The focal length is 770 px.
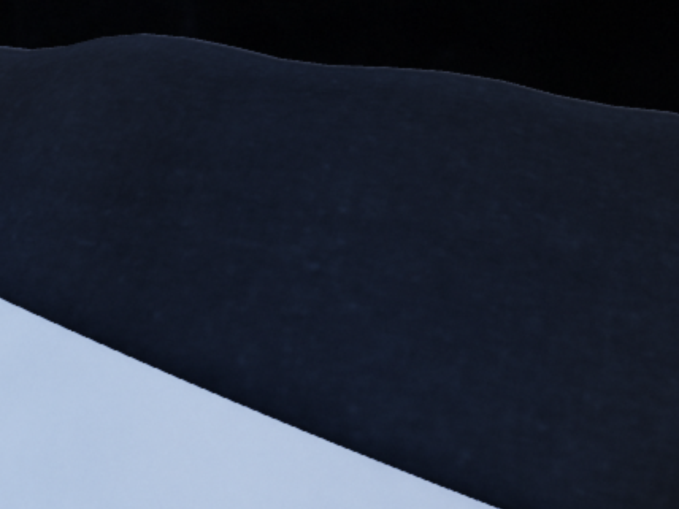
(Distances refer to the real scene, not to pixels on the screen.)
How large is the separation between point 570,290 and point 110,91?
0.134 meters

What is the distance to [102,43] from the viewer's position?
228 millimetres

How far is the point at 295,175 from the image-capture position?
0.186m

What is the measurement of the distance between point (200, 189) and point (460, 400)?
8.3 centimetres

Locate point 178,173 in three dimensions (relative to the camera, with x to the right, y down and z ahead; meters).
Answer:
(-0.040, -0.021, 0.190)

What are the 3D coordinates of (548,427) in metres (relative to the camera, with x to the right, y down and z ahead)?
(0.040, 0.033, 0.142)

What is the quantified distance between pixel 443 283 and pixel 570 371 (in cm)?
3.4

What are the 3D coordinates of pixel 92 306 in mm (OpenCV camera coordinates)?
(-57, 11, 170)

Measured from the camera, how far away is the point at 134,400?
0.146 meters

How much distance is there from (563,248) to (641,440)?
0.160 feet

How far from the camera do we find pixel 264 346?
159mm

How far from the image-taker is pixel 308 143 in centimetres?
19.1

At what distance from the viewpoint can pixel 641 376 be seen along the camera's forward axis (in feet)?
0.483

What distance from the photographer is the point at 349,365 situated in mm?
155

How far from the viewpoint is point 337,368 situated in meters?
0.154

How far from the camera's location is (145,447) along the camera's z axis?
13.9cm

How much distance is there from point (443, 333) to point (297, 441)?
0.040 m

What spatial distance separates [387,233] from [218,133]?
54mm
